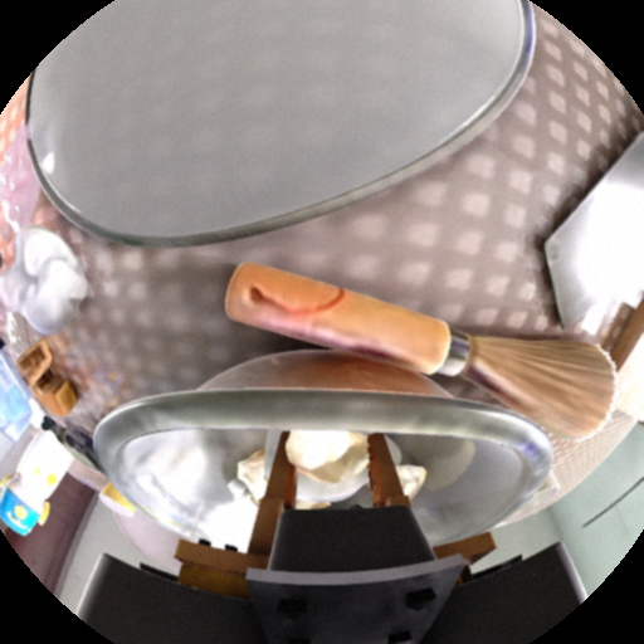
point x=588, y=395 depth value - 96 millimeters
depth reading for the cleaver at x=570, y=253 - 100 millimeters
estimated depth of the straw brush at x=528, y=379 - 104 millimeters
measured depth of point x=244, y=320 - 104 millimeters
depth of the white drink flask at x=57, y=453 - 227 millimeters
